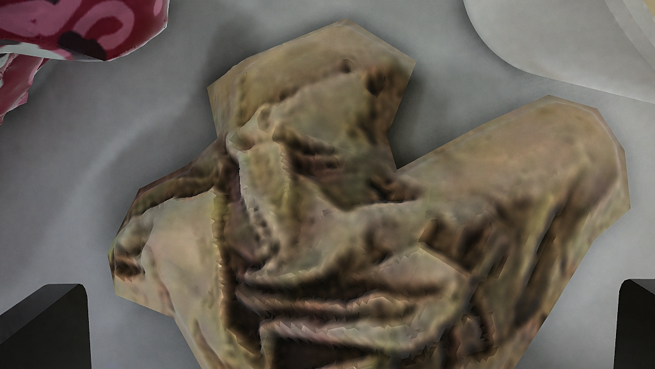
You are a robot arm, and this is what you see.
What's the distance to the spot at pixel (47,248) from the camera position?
About 17.0 cm.

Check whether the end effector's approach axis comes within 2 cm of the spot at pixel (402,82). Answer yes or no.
No.

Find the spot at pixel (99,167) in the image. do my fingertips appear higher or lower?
Lower.

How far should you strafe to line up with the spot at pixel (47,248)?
Left: 8.1 cm.

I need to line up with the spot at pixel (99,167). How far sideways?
Left: 6.5 cm.

